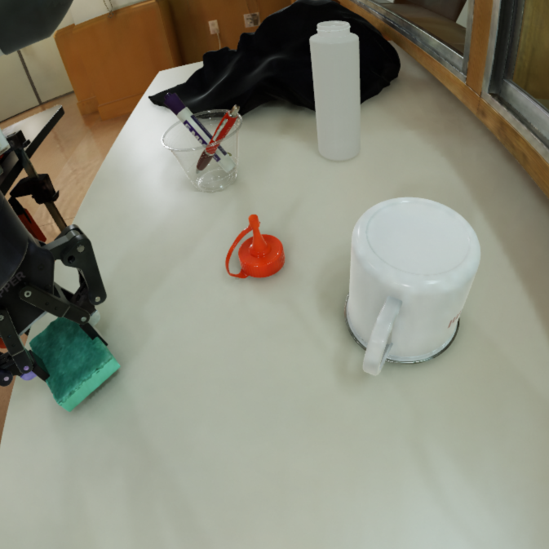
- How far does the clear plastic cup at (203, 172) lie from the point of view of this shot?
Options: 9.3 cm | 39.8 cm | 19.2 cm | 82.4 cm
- 39.8 cm
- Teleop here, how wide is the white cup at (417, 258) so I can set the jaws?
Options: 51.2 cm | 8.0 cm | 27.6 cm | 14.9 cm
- 8.0 cm
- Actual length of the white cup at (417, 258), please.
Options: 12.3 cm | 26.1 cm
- 12.3 cm
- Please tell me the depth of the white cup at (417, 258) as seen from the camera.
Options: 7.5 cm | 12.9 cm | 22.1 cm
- 22.1 cm
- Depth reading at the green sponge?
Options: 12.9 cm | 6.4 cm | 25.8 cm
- 25.8 cm
